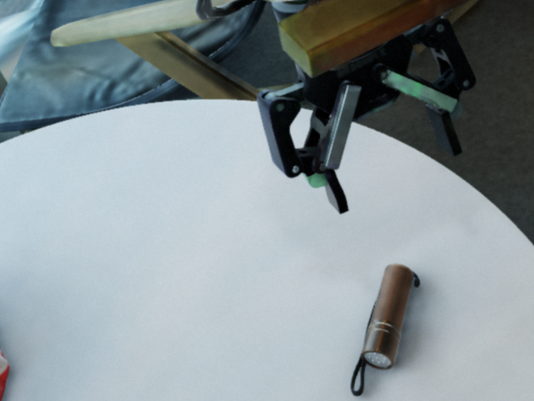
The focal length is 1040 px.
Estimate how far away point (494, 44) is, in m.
2.186
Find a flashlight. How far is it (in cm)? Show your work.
Position in the image: (394, 281)
Opposite edges: (367, 326), (400, 337)
Size in pixels = sqrt((400 - 367)^2 + (337 - 326)^2) = 35 px
True size: about 2.7 cm
Distance from the camera = focal length * true size / size in pixels = 1040 * 2.7 / 35 = 80.2 cm
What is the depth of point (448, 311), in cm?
86.2
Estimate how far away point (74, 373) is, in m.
0.973
